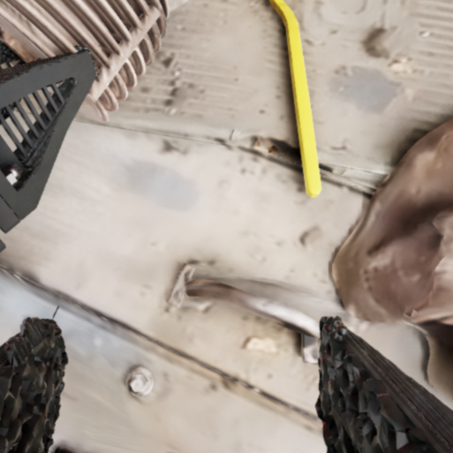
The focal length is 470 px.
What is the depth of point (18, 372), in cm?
7.5
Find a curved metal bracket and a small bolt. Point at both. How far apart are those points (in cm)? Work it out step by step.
Curved metal bracket: at (309, 352), depth ≈ 26.0 cm
Small bolt: at (141, 386), depth ≈ 26.4 cm
Gap across the image ≈ 9.5 cm
Depth gap = 26.4 - 26.0 = 0.4 cm
Distance = √(gap across the image² + depth gap²) = √(9.5² + 0.4²) = 9.5 cm
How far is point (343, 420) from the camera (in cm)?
7.8
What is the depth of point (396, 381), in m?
0.067
